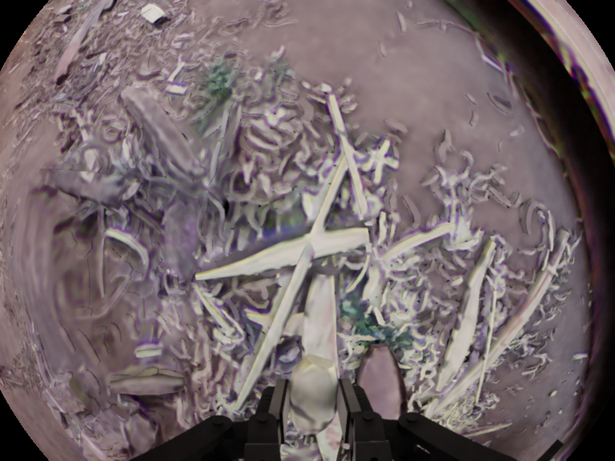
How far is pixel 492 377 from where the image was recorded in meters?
0.18

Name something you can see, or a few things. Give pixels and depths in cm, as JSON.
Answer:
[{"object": "pale wood chunk", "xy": [307, 410], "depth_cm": 11.4}, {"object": "long pale wood offcut", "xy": [539, 289], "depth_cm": 14.1}]

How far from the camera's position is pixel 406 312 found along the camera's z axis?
0.20 meters

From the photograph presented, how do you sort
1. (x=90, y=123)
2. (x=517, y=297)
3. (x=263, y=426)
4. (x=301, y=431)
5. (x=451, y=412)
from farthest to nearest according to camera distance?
1. (x=451, y=412)
2. (x=90, y=123)
3. (x=517, y=297)
4. (x=301, y=431)
5. (x=263, y=426)

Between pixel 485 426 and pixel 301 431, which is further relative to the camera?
pixel 485 426

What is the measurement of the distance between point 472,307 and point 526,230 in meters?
0.09

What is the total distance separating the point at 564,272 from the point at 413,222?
0.18 metres

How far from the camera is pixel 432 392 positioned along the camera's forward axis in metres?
0.19

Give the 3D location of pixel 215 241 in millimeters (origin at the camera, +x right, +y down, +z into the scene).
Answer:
(-78, 9, 191)

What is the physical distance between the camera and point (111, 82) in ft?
0.62

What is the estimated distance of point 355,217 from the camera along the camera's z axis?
0.20 meters

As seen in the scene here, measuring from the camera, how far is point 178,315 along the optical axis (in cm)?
18.7

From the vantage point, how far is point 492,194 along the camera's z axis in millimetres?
155

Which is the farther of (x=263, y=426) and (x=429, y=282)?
(x=429, y=282)

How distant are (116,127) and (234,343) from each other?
26.6 centimetres

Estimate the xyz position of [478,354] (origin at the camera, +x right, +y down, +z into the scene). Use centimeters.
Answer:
(17.2, 12.5, 17.4)

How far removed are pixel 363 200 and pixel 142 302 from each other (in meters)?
0.22

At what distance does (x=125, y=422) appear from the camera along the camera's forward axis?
0.11 m
